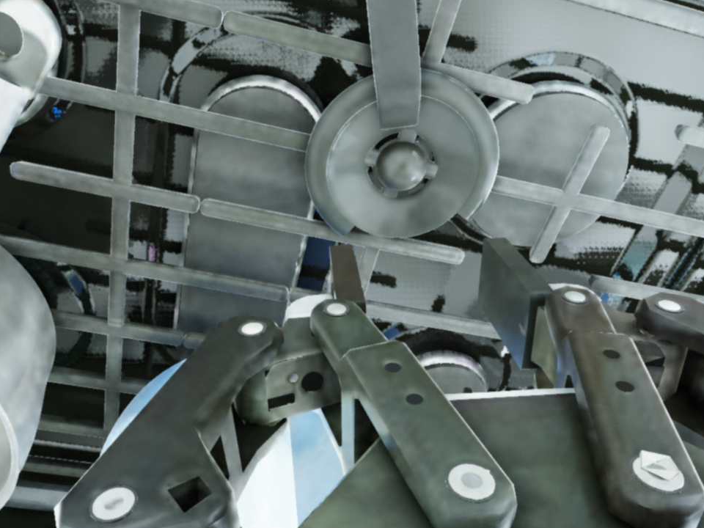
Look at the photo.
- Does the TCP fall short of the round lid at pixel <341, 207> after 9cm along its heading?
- Yep.
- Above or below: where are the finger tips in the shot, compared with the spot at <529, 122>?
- Below.
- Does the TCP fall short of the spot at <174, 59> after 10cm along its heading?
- Yep.
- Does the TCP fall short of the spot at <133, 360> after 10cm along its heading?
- Yep.
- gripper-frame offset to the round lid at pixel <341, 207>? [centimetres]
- Left by 1.2cm, down by 2.8cm and forward by 14.6cm.
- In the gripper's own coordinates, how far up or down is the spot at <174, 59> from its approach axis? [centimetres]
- Up by 4.6cm.
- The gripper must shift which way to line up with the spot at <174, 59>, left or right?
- Left.
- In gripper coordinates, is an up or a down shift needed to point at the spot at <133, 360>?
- Down.
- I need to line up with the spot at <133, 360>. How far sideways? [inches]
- Left by 6.9in.
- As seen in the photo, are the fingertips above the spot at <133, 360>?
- Yep.
